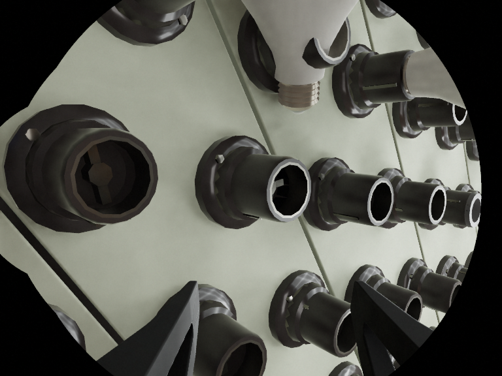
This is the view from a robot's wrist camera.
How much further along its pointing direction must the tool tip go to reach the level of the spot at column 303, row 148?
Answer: 0.159 meters
